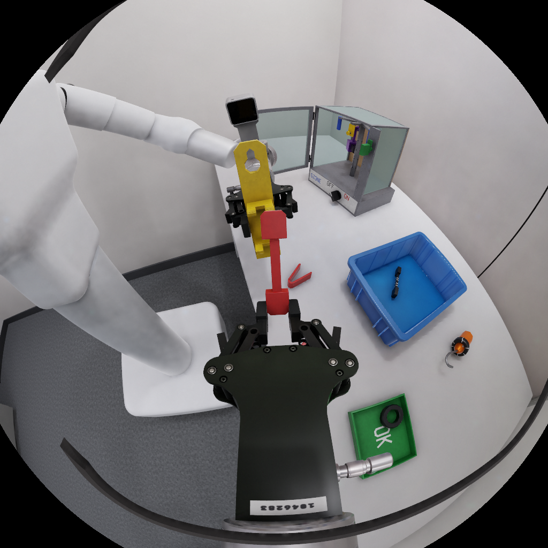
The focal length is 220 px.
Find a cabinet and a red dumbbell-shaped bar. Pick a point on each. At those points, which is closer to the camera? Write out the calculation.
Cabinet: pixel (351, 189), depth ≈ 54.5 cm
Red dumbbell-shaped bar: pixel (268, 221), depth ≈ 14.6 cm
Depths: 14.6 < 54.5
Closer: red dumbbell-shaped bar
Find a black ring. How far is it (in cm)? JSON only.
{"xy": [386, 409], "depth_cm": 26.6}
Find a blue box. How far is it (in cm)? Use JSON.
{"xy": [397, 320], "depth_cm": 37.1}
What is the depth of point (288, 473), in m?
0.062
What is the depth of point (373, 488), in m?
0.195
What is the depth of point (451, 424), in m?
0.237
